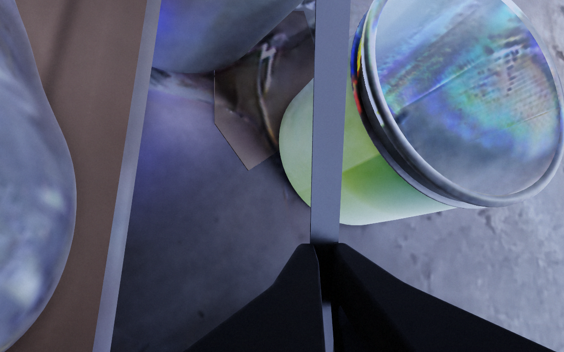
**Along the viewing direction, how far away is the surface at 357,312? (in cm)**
8.4 cm

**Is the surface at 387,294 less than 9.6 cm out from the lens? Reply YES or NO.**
YES

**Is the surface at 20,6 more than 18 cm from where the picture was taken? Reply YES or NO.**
YES

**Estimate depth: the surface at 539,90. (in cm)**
62.7 cm

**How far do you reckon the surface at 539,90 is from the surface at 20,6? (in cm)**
56.4 cm

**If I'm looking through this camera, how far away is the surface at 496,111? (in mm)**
679 mm

